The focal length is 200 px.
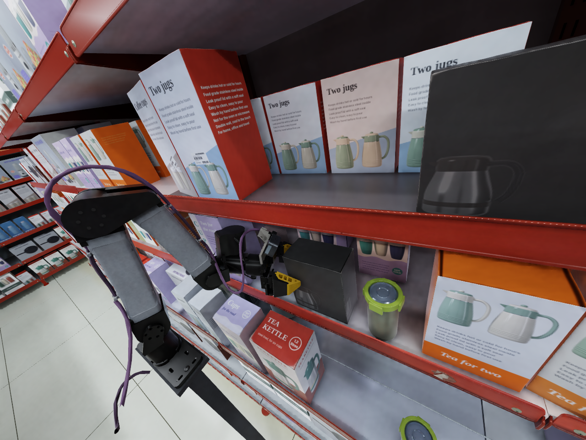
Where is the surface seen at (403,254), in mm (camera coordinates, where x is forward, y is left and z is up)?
(503, -272, -85)

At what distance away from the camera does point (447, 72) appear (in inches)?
7.37

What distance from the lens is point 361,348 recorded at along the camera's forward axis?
743 millimetres

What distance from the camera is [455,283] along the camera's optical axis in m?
0.287

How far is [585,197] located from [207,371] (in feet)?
6.501

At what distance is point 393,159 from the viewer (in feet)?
1.294

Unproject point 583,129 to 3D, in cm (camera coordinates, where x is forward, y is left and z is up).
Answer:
(16.7, -23.8, 7.4)

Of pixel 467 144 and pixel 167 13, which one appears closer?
pixel 467 144

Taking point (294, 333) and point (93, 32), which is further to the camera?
point (294, 333)

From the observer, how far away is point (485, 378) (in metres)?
0.357

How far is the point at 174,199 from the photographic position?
0.535m

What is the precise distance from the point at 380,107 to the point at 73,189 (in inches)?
61.87

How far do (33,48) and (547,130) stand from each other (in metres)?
1.121

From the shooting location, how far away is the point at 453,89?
0.627ft

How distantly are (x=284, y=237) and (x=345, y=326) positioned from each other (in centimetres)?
40.1

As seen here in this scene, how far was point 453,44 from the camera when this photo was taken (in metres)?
0.279

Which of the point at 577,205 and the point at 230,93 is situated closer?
the point at 577,205
